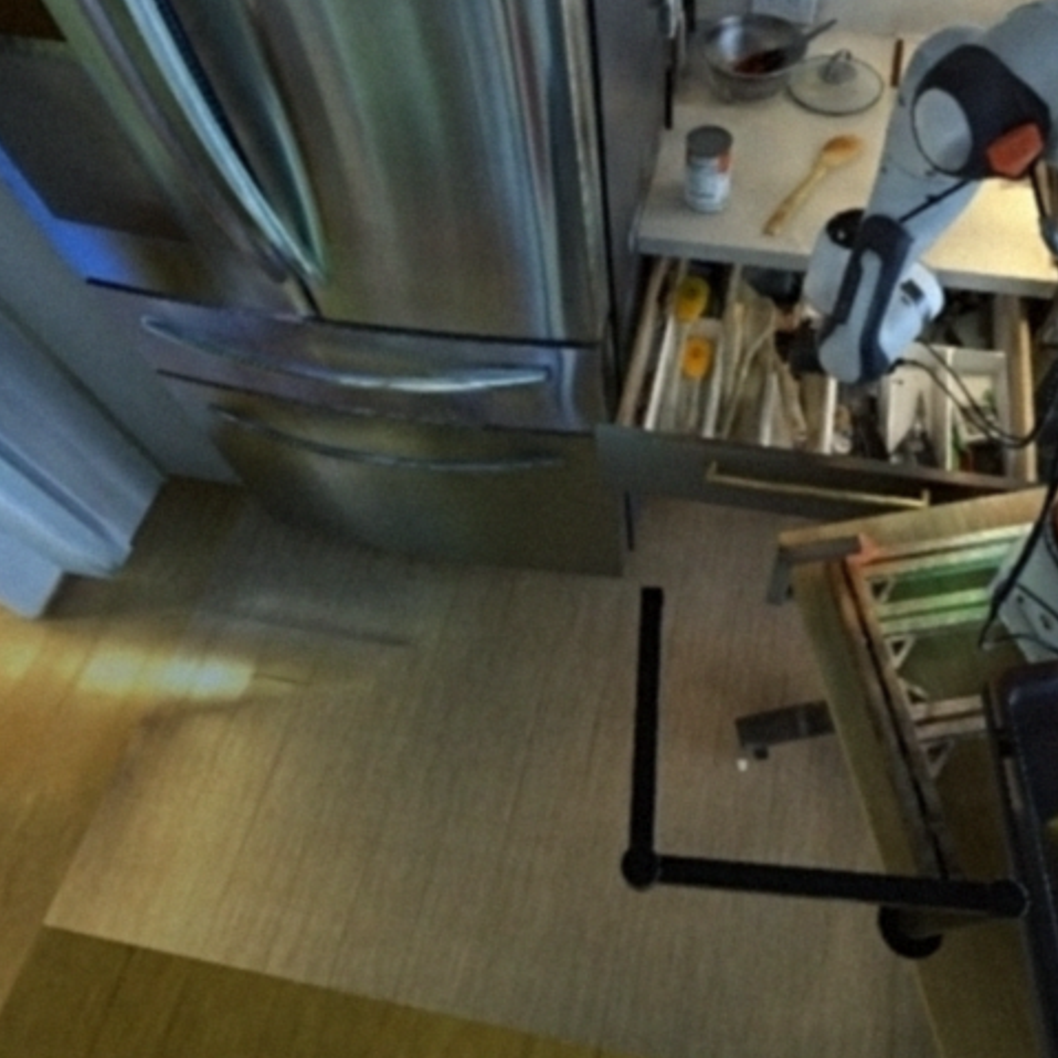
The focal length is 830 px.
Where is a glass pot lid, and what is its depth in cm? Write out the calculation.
Pixel: (816, 76)
Opposite edges: (793, 98), (876, 72)
Apparent span = √((876 - 793)² + (98 - 72)²) = 87 px
Real span ≈ 16.9 cm
Distance = focal length × real span / apparent span = 830 × 16.9 / 87 = 161.2 cm
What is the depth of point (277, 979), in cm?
164.5
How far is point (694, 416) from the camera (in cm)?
136.7
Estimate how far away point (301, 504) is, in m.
1.965
